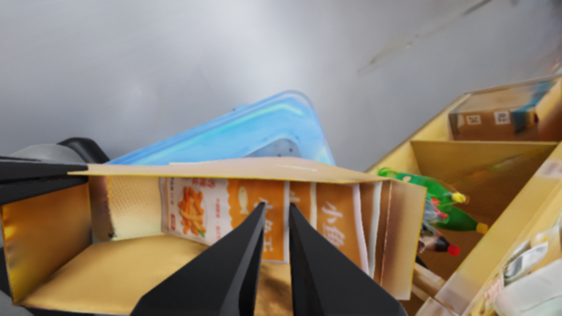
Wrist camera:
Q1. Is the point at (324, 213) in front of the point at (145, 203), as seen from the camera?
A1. yes

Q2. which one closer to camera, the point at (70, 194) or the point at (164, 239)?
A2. the point at (70, 194)

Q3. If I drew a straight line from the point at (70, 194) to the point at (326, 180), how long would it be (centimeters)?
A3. ~17.5 centimetres

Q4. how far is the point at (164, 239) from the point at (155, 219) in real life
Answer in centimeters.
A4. ~2.1 centimetres

